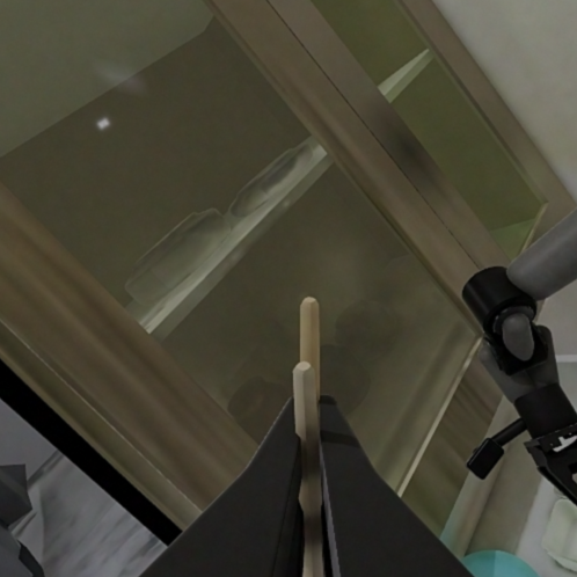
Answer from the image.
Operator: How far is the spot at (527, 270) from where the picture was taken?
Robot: approx. 0.523 m
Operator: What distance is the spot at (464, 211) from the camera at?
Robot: approx. 0.907 m
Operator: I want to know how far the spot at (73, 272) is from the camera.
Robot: approx. 0.558 m
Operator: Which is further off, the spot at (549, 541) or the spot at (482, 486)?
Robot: the spot at (482, 486)
